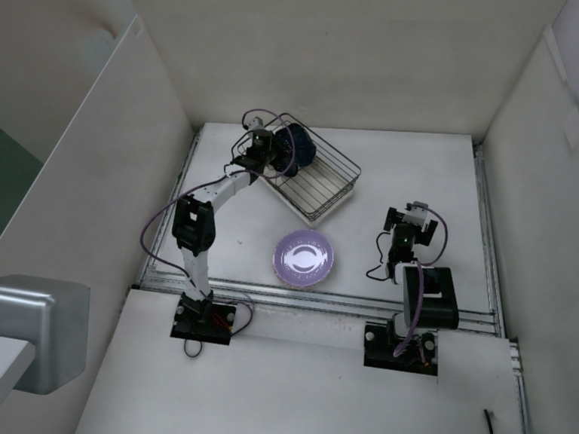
Q: would the purple plate located at (297,249) be more than 40 cm across
(yes/no)
A: No
Q: The purple plate located at (297,249) is how far from the camera? A rough figure will do.
A: 116 cm
